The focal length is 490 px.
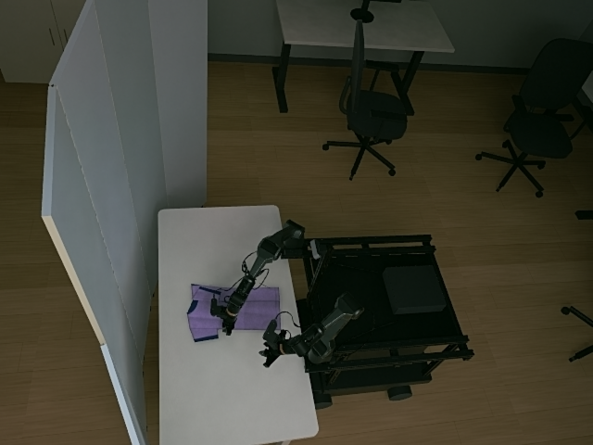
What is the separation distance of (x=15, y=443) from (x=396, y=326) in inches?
79.52

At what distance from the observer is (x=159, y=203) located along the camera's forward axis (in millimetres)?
2796

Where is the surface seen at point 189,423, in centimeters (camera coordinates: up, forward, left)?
(-81.2, 197.2, 43.3)

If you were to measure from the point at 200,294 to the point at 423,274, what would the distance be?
44.14 inches

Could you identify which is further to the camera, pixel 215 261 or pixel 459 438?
pixel 459 438

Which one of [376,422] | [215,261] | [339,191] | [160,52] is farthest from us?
[339,191]

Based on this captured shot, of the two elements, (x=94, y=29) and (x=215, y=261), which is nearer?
(x=94, y=29)

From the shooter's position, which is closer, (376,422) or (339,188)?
(376,422)

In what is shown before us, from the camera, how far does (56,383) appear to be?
268.5 cm

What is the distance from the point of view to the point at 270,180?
380.1 cm

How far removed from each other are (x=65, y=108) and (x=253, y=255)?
53.01 inches

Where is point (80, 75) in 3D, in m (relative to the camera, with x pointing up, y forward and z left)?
(0.417, 1.384, 0.615)

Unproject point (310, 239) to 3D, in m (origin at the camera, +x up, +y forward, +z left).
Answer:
(-0.090, 2.561, -0.075)

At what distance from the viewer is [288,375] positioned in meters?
2.15

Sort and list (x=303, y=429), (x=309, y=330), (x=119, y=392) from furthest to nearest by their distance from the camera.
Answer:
(x=303, y=429) > (x=309, y=330) > (x=119, y=392)

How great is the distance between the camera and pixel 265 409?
205.1 cm

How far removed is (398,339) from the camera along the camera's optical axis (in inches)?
91.60

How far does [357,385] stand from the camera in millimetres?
2690

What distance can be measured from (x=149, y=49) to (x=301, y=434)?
1744mm

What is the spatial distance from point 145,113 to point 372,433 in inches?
83.43

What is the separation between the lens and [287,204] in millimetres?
3687

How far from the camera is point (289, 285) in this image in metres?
2.42

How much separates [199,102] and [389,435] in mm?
2185
